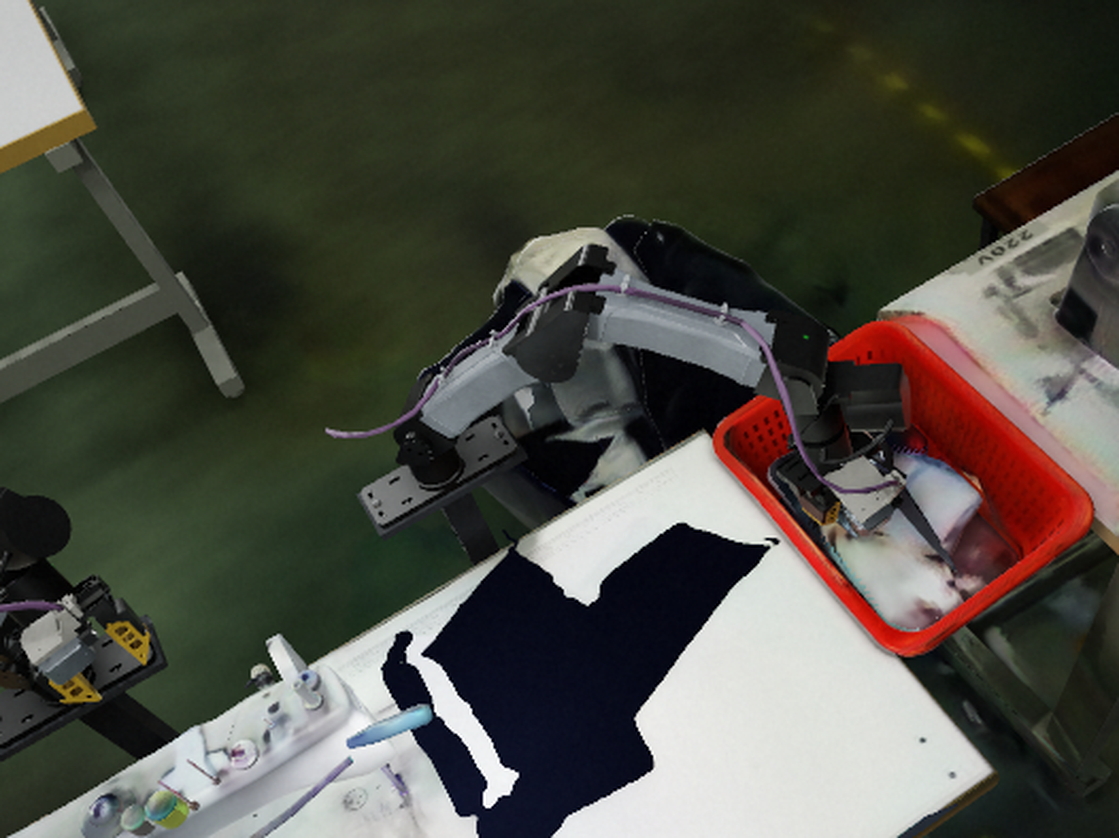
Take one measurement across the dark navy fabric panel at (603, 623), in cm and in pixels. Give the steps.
Actual size ≈ 41.3 cm
Endpoints: (442, 782), (700, 529)
Apparent size = √((700 - 442)² + (782 - 529)²) = 361 px
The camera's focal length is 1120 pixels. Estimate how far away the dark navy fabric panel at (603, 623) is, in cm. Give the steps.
Distance from the camera = focal length · actual size / apparent size = 1120 · 41.3 / 361 = 128.1 cm
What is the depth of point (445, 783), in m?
1.222
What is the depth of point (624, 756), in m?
1.211
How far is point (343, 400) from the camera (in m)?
2.637
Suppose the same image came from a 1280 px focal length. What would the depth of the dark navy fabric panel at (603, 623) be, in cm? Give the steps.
Distance from the camera = focal length · actual size / apparent size = 1280 · 41.3 / 361 = 146.4 cm
